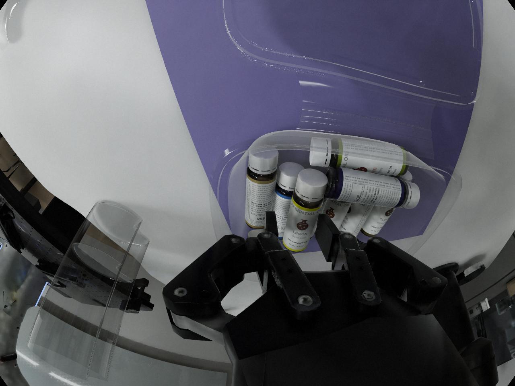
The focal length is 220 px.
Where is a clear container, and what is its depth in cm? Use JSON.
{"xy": [97, 276], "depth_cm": 16.8}
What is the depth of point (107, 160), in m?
0.189
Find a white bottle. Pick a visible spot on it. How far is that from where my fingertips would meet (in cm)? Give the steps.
Where the fingertips would meet: at (295, 224), depth: about 17.2 cm
White bottle: at (302, 226), depth: about 16.3 cm
Ahead = object depth - fingertip depth = 16.3 - 17.2 = -0.9 cm
Right of the fingertips: about 0.4 cm
Down from the fingertips: about 0.0 cm
Total distance = sqrt(ahead^2 + right^2 + down^2) = sqrt((-0.9)^2 + 0.4^2 + 0.0^2) = 1.0 cm
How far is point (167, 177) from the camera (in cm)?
20.2
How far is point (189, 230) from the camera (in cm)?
25.9
